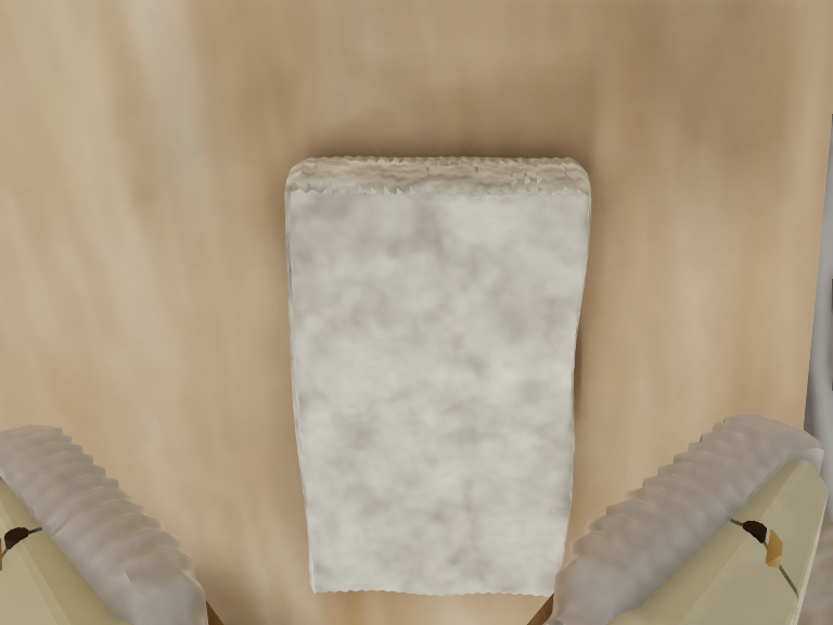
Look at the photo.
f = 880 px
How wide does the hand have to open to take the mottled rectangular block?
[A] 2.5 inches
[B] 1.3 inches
[A] 2.5 inches
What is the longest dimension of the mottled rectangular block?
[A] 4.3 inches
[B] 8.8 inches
[A] 4.3 inches
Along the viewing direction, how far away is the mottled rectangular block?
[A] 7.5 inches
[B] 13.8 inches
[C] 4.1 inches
[A] 7.5 inches
